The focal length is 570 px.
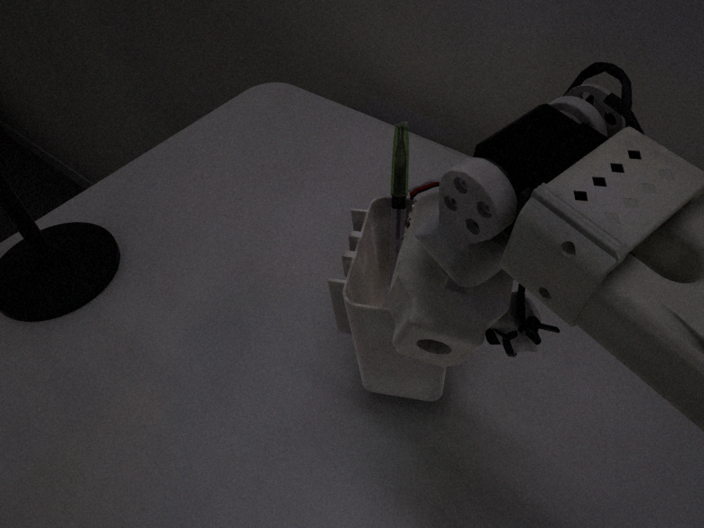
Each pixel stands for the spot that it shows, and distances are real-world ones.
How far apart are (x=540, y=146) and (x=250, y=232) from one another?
384 mm

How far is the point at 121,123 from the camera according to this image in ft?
4.112

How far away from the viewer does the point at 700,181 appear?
0.157 metres

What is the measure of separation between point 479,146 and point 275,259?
0.343 meters

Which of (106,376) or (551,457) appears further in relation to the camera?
(106,376)

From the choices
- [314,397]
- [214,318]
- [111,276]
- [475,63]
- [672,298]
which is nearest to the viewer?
[672,298]

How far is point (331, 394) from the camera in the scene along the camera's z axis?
0.404 m

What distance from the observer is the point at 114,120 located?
1.270m

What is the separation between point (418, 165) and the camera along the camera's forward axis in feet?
1.867

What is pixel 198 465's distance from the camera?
37.7 cm

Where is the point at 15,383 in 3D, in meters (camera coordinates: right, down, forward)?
(-0.253, 0.090, 0.431)

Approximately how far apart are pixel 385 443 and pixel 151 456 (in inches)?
6.15

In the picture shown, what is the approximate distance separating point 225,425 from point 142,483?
0.204ft

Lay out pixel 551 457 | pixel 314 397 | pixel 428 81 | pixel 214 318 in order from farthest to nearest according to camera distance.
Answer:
1. pixel 428 81
2. pixel 214 318
3. pixel 314 397
4. pixel 551 457

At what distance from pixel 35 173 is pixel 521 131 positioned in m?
1.992

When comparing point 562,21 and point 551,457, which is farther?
point 562,21

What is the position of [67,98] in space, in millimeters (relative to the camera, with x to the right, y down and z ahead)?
(-684, -398, 1383)

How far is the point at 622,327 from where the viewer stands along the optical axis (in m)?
0.150

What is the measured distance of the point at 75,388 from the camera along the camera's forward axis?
0.424 meters

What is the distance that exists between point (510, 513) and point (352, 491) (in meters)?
0.095

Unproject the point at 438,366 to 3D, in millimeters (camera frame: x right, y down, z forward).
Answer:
(51, 61, 339)

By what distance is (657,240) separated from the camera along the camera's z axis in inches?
6.59

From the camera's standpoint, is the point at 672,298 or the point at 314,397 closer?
the point at 672,298
